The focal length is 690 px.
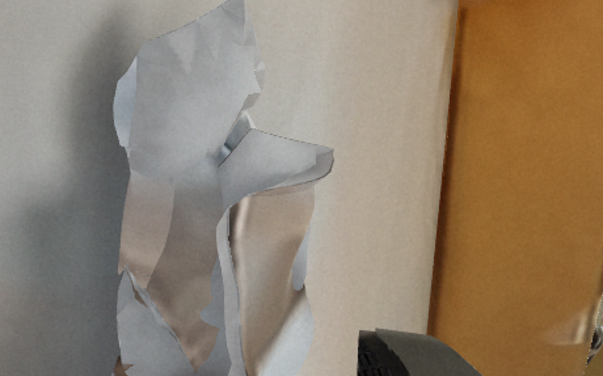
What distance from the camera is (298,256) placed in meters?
0.139

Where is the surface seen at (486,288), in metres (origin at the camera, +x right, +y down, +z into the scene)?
(0.127, 0.069, 0.466)

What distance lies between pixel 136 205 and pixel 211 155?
0.66 inches

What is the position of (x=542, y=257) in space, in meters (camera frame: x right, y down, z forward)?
(0.154, 0.045, 0.439)

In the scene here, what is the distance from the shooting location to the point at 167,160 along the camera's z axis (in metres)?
0.123

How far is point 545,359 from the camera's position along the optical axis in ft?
1.528

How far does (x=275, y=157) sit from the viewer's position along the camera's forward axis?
0.132 m

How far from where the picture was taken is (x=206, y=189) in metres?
0.128

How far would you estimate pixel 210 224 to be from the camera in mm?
128

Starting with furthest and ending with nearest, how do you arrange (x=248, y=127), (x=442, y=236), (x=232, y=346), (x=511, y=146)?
1. (x=442, y=236)
2. (x=511, y=146)
3. (x=248, y=127)
4. (x=232, y=346)

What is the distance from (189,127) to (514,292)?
38.2cm

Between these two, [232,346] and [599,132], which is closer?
[232,346]

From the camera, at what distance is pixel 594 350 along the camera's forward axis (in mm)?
484

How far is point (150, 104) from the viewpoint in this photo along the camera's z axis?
121mm

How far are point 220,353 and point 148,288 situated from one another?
2.8 centimetres

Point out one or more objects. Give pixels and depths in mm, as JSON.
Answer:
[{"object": "crumpled white sheet", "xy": [176, 328], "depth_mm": 134}]

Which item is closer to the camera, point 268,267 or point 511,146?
point 268,267

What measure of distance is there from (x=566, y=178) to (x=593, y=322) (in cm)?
9.8
